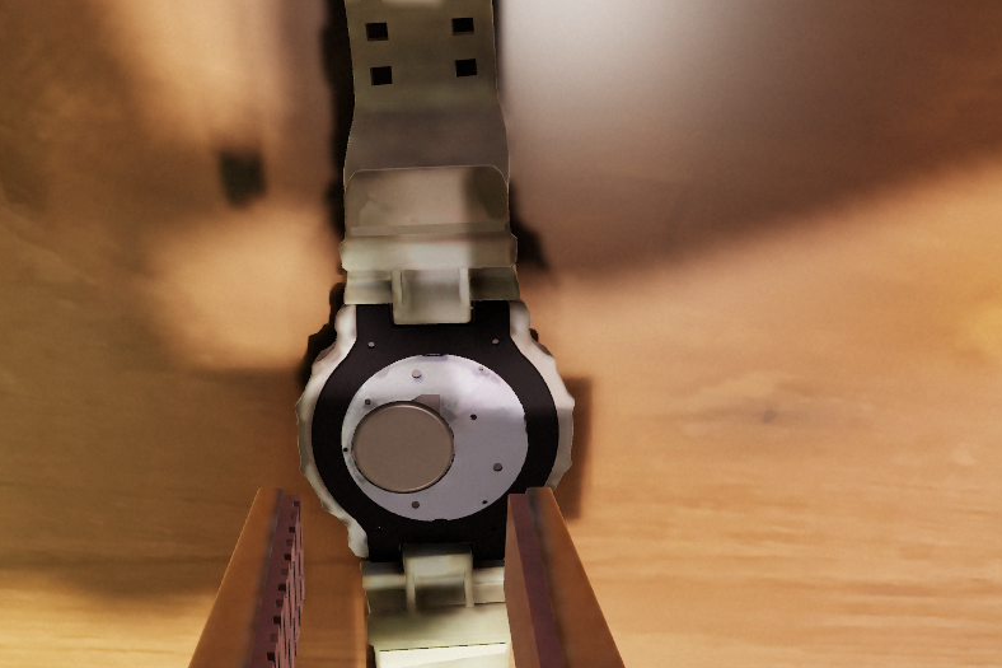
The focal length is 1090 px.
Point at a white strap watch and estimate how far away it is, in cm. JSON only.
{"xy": [430, 160], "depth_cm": 18.3}
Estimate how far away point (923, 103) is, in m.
0.20
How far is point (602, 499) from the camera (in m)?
0.23
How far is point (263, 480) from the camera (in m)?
0.23
